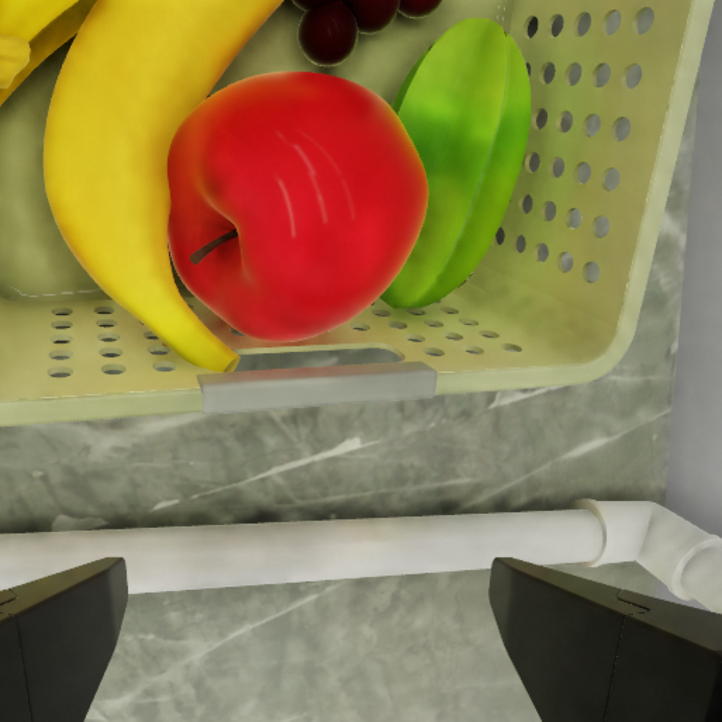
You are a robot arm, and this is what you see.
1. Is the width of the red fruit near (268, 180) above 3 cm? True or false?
True
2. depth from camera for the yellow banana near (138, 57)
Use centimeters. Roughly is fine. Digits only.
21
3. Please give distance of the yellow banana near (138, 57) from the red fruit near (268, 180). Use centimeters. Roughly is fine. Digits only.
5
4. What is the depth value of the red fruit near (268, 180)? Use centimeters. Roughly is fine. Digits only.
20
